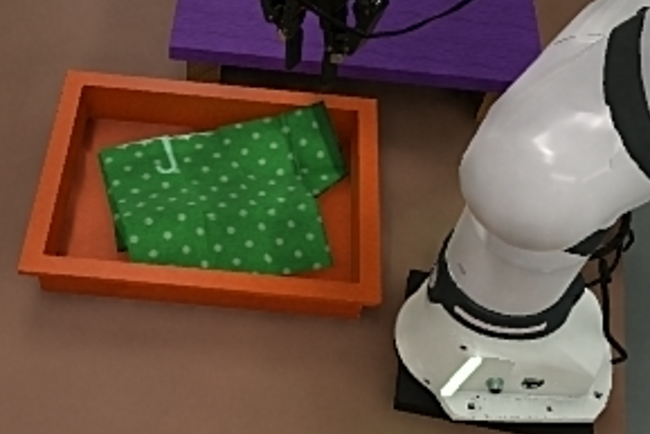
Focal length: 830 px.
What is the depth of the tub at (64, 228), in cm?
91.3
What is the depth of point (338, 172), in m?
1.00
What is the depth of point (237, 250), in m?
0.92
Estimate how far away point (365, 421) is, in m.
0.85
